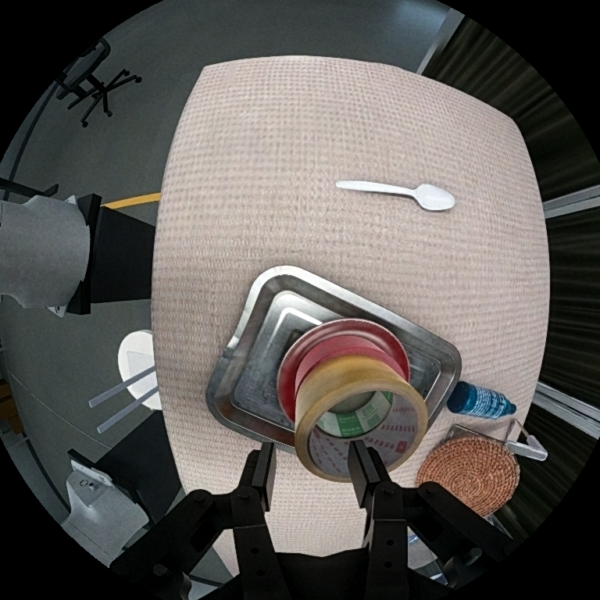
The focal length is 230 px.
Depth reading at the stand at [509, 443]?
6.1 in

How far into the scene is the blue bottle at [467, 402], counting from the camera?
7.4 in

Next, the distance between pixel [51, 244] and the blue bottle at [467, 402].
20.4 in

